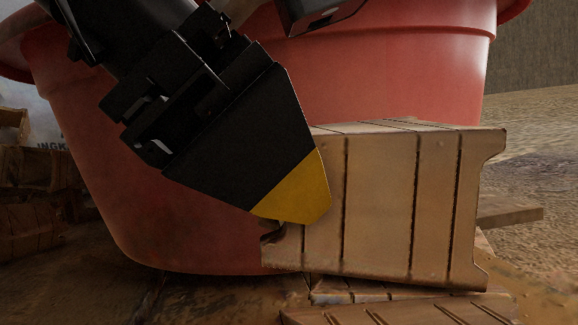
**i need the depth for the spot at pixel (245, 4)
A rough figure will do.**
18 cm

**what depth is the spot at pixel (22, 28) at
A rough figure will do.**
27 cm

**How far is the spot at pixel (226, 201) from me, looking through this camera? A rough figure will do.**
13 cm

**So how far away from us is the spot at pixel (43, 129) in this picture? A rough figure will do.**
76 cm

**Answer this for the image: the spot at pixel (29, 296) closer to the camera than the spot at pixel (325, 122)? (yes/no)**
no

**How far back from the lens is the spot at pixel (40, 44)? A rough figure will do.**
33 cm

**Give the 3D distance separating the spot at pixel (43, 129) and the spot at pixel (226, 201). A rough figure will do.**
82 cm

